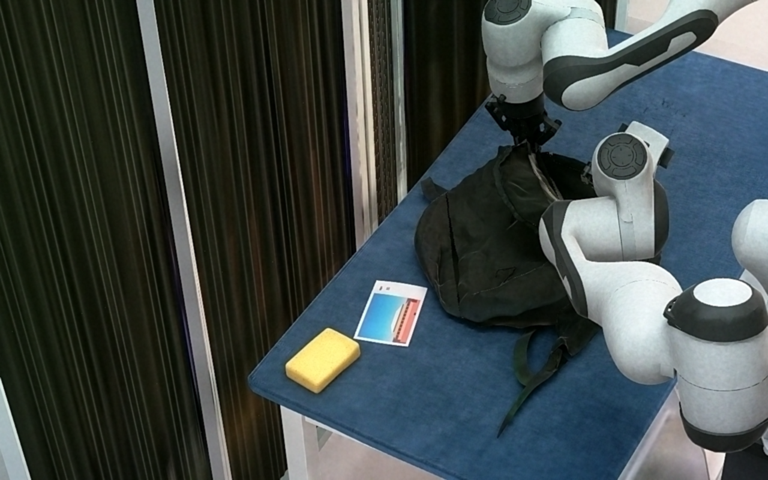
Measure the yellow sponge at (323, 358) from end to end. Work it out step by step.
Real size ≈ 11.0 cm
Opposite edges: (297, 382), (347, 337)
Size in pixels = √((347 - 297)² + (382 - 337)²) = 67 px
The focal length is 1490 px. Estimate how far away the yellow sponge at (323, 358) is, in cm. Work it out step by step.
Distance from the camera = focal length · real size / size in pixels = 1490 · 11.0 / 67 = 244.6 cm
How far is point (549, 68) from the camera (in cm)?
212.4
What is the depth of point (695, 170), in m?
2.697
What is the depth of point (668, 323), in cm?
178.1
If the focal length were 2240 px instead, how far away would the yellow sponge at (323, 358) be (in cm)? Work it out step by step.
Distance from the camera = focal length · real size / size in pixels = 2240 · 11.0 / 67 = 367.8 cm
